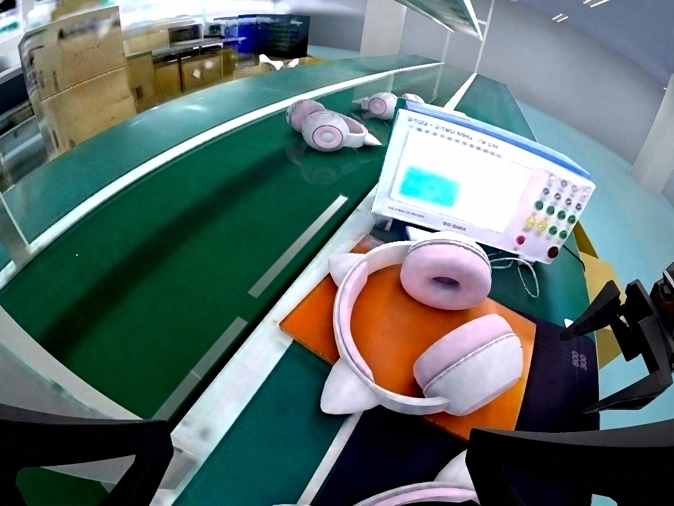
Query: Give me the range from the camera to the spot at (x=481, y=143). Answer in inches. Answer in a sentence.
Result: From the viewpoint of this photo, the spot at (x=481, y=143) is 12 inches away.
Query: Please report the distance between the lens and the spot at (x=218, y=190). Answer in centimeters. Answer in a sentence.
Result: Measured from the camera, the spot at (x=218, y=190) is 47 centimeters away.
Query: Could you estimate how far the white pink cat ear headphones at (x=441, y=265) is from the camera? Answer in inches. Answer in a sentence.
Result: In camera coordinates, the white pink cat ear headphones at (x=441, y=265) has a depth of 11 inches.
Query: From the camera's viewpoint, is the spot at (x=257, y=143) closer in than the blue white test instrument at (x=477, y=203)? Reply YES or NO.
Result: NO.
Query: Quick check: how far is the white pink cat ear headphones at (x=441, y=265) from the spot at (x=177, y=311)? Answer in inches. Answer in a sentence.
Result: The vector from the white pink cat ear headphones at (x=441, y=265) to the spot at (x=177, y=311) has a length of 11 inches.
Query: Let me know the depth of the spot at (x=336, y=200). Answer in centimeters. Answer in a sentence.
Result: The spot at (x=336, y=200) has a depth from the camera of 48 centimeters.
